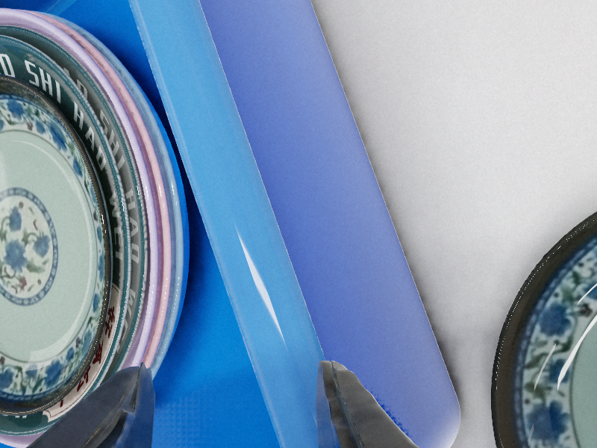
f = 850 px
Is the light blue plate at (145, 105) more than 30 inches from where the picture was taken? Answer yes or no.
No.
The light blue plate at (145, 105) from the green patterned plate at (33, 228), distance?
Around 3.3 inches.
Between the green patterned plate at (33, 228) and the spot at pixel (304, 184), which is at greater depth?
The green patterned plate at (33, 228).
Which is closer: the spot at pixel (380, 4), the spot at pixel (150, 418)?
The spot at pixel (150, 418).
